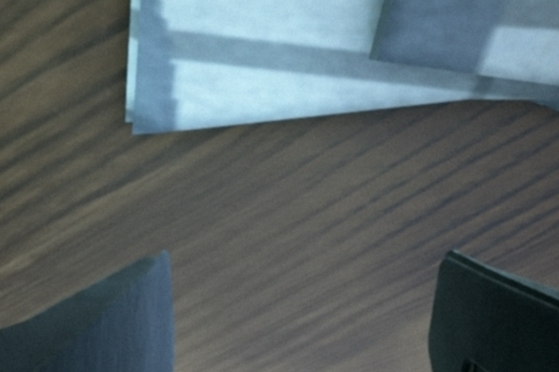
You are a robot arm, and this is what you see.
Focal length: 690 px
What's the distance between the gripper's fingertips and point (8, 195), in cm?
11.5
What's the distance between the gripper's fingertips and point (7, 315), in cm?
15.3
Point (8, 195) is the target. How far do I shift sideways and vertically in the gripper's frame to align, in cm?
left 7.0, down 2.5
